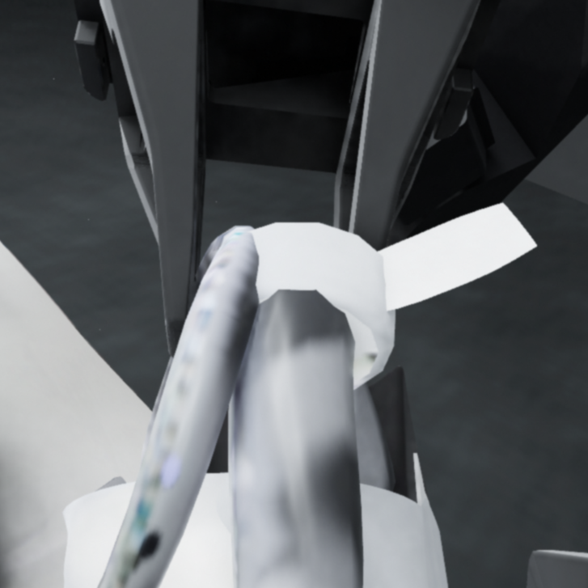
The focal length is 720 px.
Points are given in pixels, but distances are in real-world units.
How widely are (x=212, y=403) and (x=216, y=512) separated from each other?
0.160 feet

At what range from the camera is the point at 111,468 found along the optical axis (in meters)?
0.538

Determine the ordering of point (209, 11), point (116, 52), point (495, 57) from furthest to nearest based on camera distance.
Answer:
1. point (495, 57)
2. point (209, 11)
3. point (116, 52)

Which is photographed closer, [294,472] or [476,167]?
[294,472]

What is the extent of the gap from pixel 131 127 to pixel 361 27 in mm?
62

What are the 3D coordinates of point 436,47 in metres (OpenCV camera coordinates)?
(0.027, -0.045, 0.140)

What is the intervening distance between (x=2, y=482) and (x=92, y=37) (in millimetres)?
413

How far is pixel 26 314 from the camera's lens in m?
0.736

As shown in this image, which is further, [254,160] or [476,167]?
[476,167]

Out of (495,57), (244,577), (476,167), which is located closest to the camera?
(244,577)

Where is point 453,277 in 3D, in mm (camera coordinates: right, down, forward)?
(23, -2, 106)

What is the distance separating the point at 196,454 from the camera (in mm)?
86

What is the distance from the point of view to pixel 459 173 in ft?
1.423

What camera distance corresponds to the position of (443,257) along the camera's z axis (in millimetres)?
111

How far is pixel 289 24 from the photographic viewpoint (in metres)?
0.190

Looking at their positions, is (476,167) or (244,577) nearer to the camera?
(244,577)

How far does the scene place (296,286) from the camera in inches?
4.00

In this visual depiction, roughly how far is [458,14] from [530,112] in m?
0.338

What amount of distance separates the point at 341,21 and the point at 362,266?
10.1cm

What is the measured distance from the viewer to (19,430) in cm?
56.9

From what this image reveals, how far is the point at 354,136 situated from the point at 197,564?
100 mm

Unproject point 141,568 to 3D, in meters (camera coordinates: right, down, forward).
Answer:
(-0.018, 0.033, 0.084)

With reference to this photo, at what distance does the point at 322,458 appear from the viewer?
88mm
